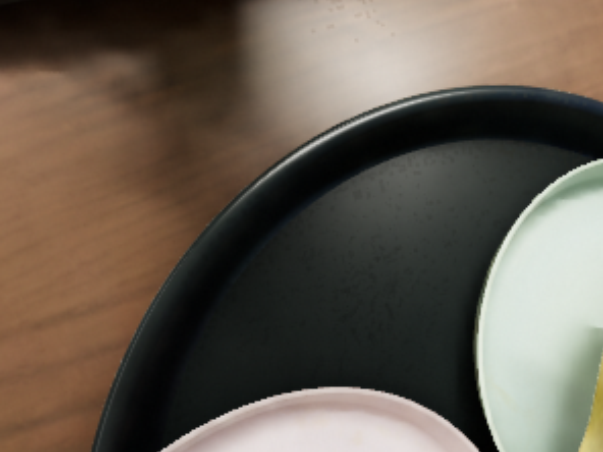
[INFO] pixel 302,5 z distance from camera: 21.0 cm
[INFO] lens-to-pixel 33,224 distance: 18.9 cm
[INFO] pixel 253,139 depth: 20.0 cm
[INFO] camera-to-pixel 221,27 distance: 20.5 cm
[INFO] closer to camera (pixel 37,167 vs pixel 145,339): pixel 145,339
